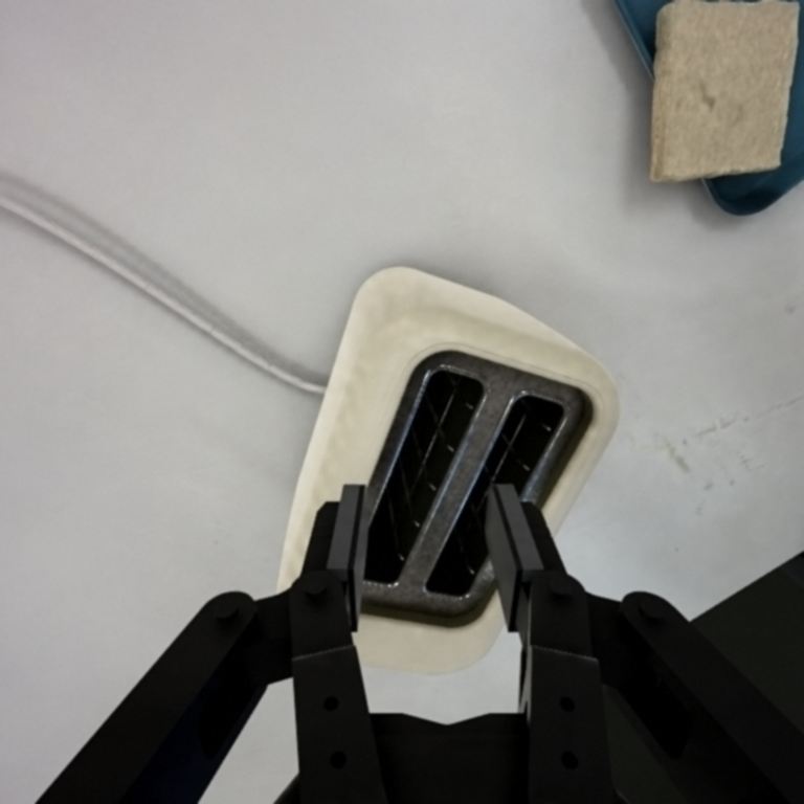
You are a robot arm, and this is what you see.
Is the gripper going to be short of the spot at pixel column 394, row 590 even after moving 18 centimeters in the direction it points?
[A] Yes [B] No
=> B
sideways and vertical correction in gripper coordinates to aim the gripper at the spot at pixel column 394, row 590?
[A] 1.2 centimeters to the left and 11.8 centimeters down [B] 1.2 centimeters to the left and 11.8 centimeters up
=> A
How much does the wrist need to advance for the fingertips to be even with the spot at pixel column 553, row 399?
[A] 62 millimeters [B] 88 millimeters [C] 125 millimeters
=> B
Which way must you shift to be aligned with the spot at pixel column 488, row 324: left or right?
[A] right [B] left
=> A
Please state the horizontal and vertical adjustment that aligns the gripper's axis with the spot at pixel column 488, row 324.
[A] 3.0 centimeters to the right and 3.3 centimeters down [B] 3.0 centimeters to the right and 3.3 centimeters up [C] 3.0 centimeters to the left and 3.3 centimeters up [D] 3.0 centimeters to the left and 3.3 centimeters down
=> B
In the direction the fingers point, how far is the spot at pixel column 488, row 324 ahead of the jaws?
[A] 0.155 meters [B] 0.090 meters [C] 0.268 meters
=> B
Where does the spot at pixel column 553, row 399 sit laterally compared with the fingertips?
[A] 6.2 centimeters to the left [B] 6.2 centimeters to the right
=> B
